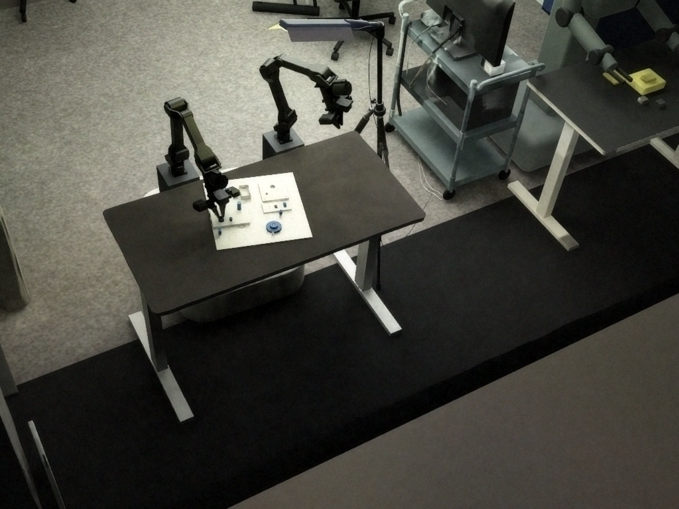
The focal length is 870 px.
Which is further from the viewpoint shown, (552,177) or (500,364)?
(552,177)

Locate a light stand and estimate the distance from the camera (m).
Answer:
[331, 27], 3.224 m

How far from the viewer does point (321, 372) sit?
396.4 cm

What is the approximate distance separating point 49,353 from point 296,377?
1.125 metres

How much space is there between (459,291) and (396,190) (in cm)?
87.3

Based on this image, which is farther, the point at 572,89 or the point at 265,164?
the point at 572,89

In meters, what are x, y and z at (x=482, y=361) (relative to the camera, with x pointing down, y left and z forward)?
(0.502, -0.669, 4.062)

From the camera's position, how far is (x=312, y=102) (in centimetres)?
526.5

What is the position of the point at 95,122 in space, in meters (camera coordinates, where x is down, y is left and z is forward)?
(-0.765, 1.409, 5.012)

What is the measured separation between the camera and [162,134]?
498.1cm

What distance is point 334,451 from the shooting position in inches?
145.67

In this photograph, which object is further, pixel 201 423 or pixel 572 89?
pixel 572 89

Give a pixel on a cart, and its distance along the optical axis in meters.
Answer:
(451, 129), 4.503 meters

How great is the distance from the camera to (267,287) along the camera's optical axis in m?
4.124

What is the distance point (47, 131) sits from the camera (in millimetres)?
4932

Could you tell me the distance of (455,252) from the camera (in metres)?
4.513

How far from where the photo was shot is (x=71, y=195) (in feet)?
15.124

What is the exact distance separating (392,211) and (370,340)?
774 mm

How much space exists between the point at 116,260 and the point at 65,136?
1010 millimetres
